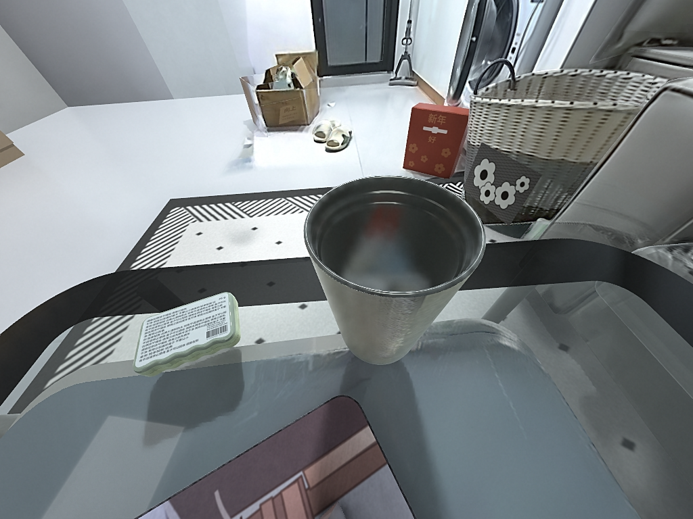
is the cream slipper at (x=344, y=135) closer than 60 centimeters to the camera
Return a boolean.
False
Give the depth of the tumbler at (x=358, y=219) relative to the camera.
15.7 centimeters.
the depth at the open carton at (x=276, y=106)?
155.5 centimeters.
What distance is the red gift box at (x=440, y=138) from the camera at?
106.2 centimeters.
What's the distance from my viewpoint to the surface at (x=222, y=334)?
19.7 centimeters.
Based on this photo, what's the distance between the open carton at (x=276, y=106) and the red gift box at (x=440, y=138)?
113.1 centimeters.
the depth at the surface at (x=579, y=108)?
56.3 centimeters.
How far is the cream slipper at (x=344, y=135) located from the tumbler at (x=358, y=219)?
157.9 centimeters.
